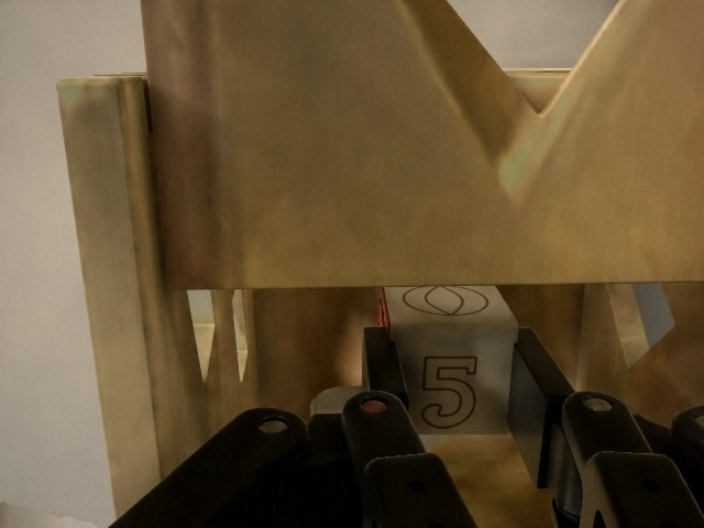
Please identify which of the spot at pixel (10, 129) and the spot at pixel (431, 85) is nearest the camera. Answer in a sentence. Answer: Between the spot at pixel (10, 129) and the spot at pixel (431, 85), the one more in the foreground is the spot at pixel (431, 85).
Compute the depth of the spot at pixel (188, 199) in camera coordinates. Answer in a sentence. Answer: The image puts the spot at pixel (188, 199) at a depth of 11.5 centimeters.
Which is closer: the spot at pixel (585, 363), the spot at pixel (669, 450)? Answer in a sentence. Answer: Checking the spot at pixel (585, 363) against the spot at pixel (669, 450), the one with less depth is the spot at pixel (669, 450).
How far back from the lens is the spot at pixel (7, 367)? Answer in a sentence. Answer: The estimated depth of the spot at pixel (7, 367) from the camera is 26.4 centimeters.
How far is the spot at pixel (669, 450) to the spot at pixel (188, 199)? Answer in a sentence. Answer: A string stretched from the spot at pixel (669, 450) to the spot at pixel (188, 199) would measure 9.5 centimeters.
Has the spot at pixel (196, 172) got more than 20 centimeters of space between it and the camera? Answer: No
